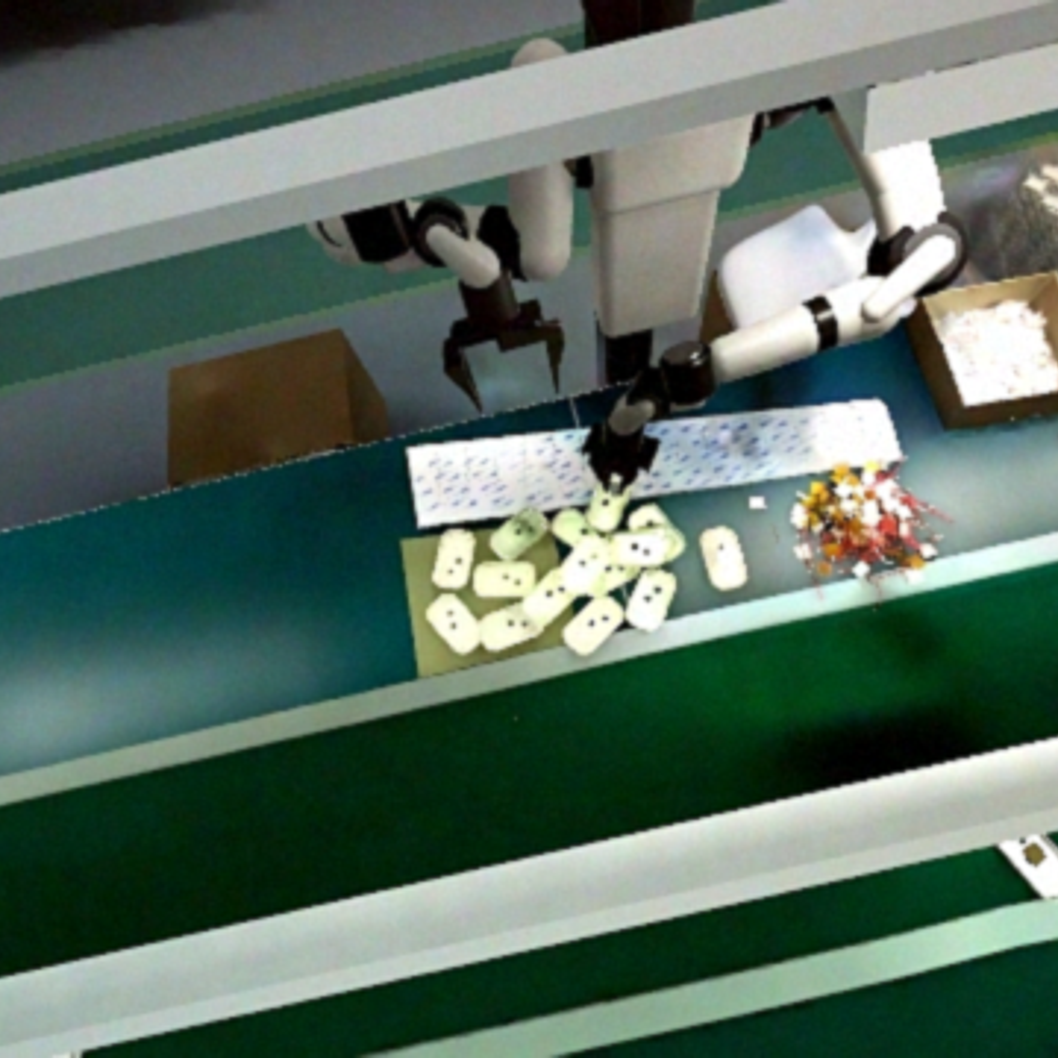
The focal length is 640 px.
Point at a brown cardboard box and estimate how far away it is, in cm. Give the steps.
Location: (1050, 292)
Edge pixels: (995, 282), (1019, 419)
Size in pixels = √((1019 − 995)² + (419 − 282)²) = 139 px
Real size ≈ 23.6 cm
Distance from the camera = focal length × real size ÷ size in pixels = 640 × 23.6 ÷ 139 = 108.7 cm
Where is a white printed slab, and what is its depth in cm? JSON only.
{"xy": [821, 436], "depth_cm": 104.6}
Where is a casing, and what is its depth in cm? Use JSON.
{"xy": [1038, 874], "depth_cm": 80.7}
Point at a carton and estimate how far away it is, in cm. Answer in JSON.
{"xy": [298, 392], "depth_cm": 166.3}
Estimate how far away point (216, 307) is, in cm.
228.1
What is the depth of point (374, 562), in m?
1.052
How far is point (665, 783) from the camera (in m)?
0.890
